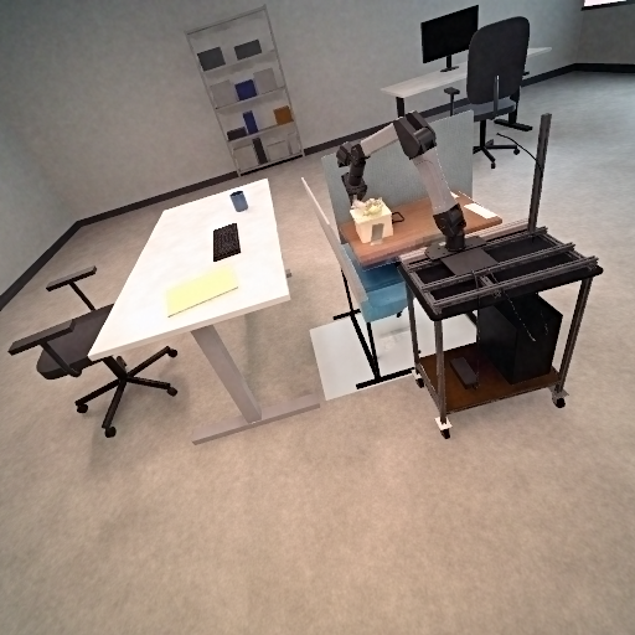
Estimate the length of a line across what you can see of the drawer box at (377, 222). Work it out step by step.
True size ~ 15.1 cm
Edge pixels: (356, 229), (391, 219)
Apparent size = sqrt((391 - 356)**2 + (229 - 219)**2) = 36 px
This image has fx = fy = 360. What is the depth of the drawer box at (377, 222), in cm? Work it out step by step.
Distance from the camera = focal length * true size / apparent size = 360 * 15.1 / 36 = 151.0 cm
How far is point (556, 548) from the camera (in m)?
1.100
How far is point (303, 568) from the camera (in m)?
1.228
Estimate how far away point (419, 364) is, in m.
1.594
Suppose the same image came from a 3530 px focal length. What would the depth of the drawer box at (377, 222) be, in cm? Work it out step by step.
Distance from the camera = focal length * true size / apparent size = 3530 * 15.1 / 36 = 1480.6 cm
